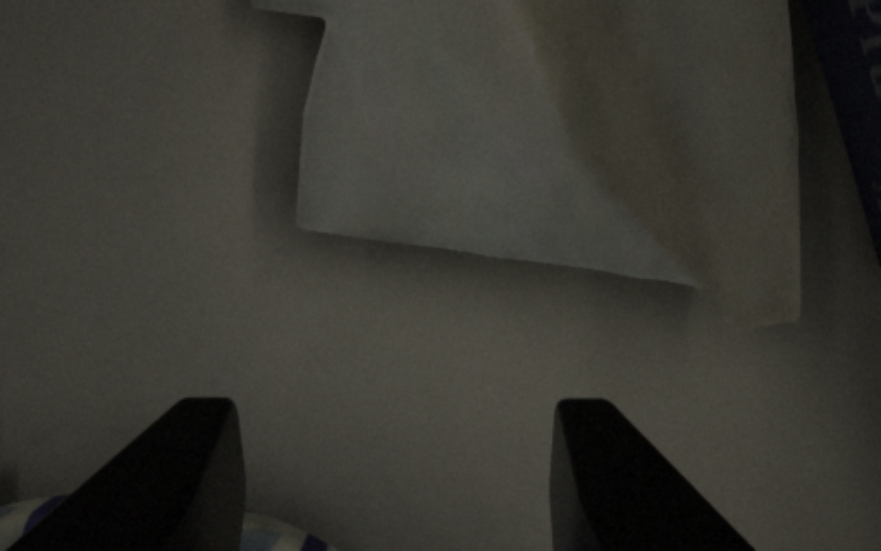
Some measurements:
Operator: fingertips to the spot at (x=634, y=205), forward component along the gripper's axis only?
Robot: 11.2 centimetres
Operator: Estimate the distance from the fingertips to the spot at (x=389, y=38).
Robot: 12.9 centimetres
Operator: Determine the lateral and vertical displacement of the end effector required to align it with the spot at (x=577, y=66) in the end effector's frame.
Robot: right by 2.9 centimetres / down by 1.1 centimetres
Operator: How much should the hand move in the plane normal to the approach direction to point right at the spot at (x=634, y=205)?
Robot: right by 4.0 centimetres / down by 3.4 centimetres
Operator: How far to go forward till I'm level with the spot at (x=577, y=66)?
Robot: 12.4 centimetres
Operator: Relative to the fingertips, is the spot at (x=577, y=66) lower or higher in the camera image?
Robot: higher
